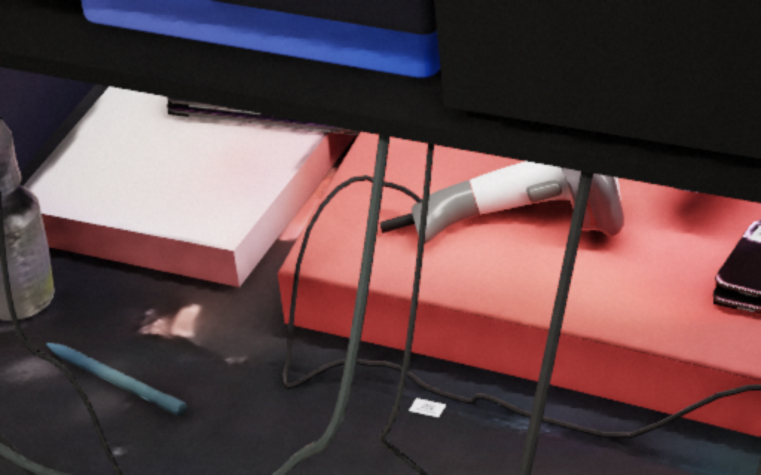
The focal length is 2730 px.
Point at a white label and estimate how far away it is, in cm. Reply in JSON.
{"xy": [419, 404], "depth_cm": 194.7}
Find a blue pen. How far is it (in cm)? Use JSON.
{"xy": [81, 358], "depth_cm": 200.9}
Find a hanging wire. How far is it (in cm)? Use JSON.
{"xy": [538, 419], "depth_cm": 149.7}
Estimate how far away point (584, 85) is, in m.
1.467
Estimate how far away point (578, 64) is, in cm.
146.0
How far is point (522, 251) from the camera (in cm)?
199.1
